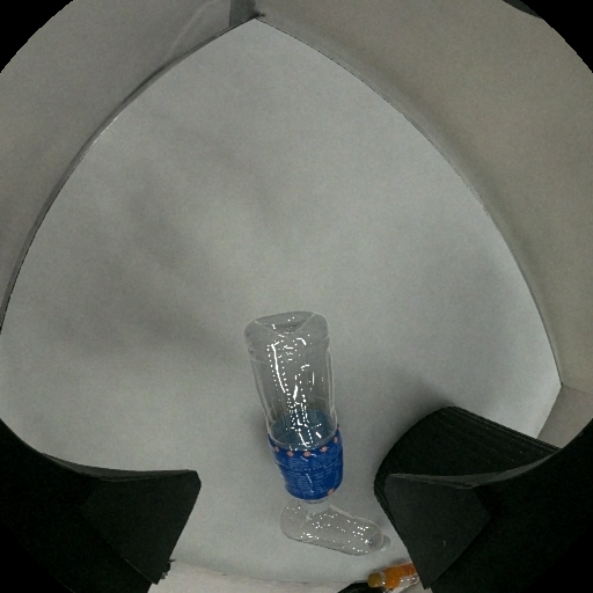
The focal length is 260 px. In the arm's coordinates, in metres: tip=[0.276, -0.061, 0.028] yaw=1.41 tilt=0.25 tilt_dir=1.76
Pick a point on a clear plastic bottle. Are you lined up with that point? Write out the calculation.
Clear plastic bottle: pixel (297, 433)
Spot straight below the gripper: (264, 391)
Gap right in the image ≈ 0.021 m
Gap up in the image ≈ -0.032 m
Image right, in the arm's axes = (cos(yaw), sin(yaw)) = (cos(1.41), sin(1.41)) = (0.160, 0.987)
Image up, in the arm's axes = (-sin(yaw), cos(yaw)) = (-0.987, 0.160)
Move = gap right × image right + gap up × image up = 0.021 × (0.160, 0.987) + (-0.032) × (-0.987, 0.160) = (0.035, 0.016) m
Goal = tip + move = (0.276, -0.061) + (0.035, 0.016) = (0.311, -0.045) m
Distance to move = √(0.035² + 0.016²) = 0.038 m
Lined up (within 0.02 m)? 0.038 ≥ 0.02, so no
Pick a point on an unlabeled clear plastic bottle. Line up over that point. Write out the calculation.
Unlabeled clear plastic bottle: pixel (332, 524)
Spot straight below the gripper: (264, 391)
Gap right in the image ≈ 0.064 m
Gap up in the image ≈ -0.182 m
Image right, in the arm's axes = (cos(yaw), sin(yaw)) = (cos(1.41), sin(1.41)) = (0.160, 0.987)
Image up, in the arm's axes = (-sin(yaw), cos(yaw)) = (-0.987, 0.160)
Move = gap right × image right + gap up × image up = 0.064 × (0.160, 0.987) + (-0.182) × (-0.987, 0.160) = (0.190, 0.034) m
Goal = tip + move = (0.276, -0.061) + (0.190, 0.034) = (0.466, -0.027) m
Distance to move = √(0.190² + 0.034²) = 0.193 m
Lined up to begin with (within 0.02 m)? 0.193 ≥ 0.02, so no
